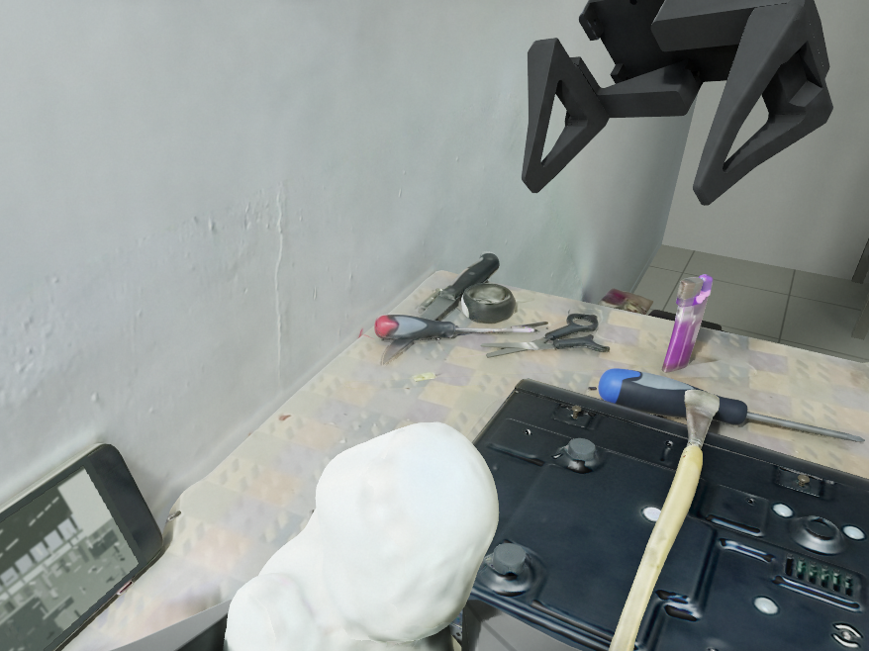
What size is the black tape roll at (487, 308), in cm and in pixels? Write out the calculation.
True span ≈ 4.6 cm
Edge pixels: (461, 303), (515, 303)
Span in pixels = 515 - 461 = 54 px
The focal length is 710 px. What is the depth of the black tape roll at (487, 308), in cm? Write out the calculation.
Distance = focal length · true span / span in pixels = 710 · 4.6 / 54 = 60.5 cm
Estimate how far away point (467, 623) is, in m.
0.10
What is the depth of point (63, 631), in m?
0.33
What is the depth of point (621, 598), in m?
0.32
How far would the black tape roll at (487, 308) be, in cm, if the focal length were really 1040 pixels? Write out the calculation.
Distance = focal length · true span / span in pixels = 1040 · 4.6 / 54 = 88.6 cm
